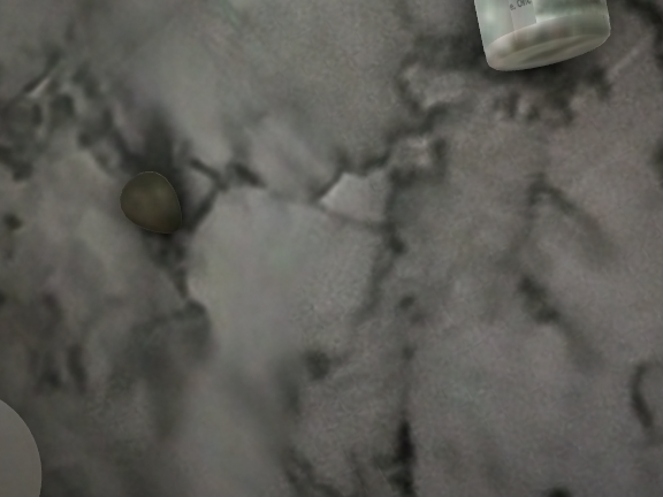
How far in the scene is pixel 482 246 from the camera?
17.4 cm

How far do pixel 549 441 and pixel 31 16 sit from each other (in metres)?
0.169

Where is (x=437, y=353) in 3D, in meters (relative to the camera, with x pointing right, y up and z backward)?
(0.026, -0.026, -0.173)

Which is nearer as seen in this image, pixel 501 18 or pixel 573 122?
pixel 501 18

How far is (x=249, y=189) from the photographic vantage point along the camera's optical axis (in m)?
0.176

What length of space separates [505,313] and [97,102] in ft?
0.381

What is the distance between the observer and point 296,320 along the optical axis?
0.174 metres

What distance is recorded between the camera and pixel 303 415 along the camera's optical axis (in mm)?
173

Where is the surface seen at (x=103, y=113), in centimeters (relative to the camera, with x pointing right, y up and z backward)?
(-5.8, 3.4, -17.8)

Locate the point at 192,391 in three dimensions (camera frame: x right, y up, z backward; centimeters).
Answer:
(-3.4, -3.6, -17.4)

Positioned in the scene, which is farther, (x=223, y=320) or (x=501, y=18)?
(x=223, y=320)

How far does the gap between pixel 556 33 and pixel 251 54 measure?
0.074m

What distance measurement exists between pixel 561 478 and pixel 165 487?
0.097 m

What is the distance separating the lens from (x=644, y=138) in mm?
175

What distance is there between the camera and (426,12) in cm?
17.8

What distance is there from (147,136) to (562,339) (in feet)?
0.379

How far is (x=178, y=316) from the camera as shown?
17.5 cm

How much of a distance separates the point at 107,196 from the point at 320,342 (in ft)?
0.214

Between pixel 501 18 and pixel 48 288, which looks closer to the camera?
pixel 501 18

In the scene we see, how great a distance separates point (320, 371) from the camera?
0.569 feet

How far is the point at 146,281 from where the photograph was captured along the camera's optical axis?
6.92 inches
